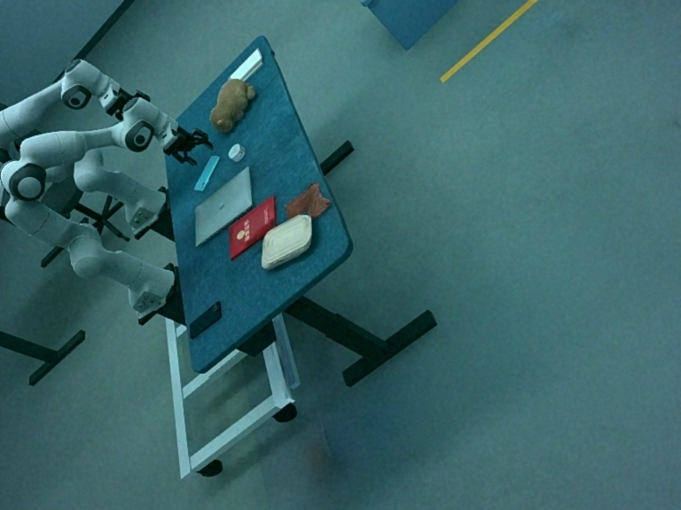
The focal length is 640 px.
1. is the point at (180, 211) closer than 5m to the camera
Answer in JSON.
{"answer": true}
2. Please report the distance between the lens and the red certificate folder at (254, 221). Use metres. Round it. Answer in JSON.
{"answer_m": 2.3}
3. what is distance of the silver laptop at (227, 199) to the camera
Use metres. Round it. Answer in JSON.
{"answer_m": 2.4}
4. please estimate depth for the brown cloth at (309, 199)
Use metres. Round it. Answer in JSON.
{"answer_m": 2.1}
5. I need the actual distance from the brown plush toy at (234, 108) to the silver laptop at (227, 199), not the on-screen one. Use metres. Round it. Answer in JSON.
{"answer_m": 0.5}
